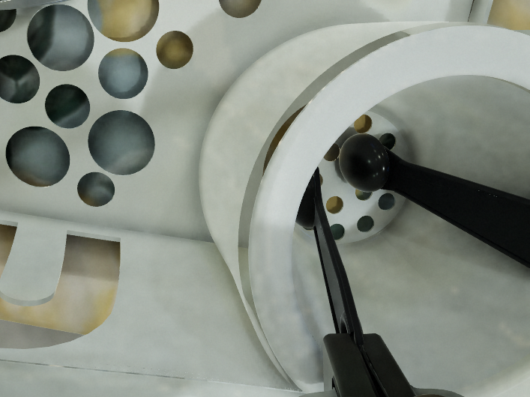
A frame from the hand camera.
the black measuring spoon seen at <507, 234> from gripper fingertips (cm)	8
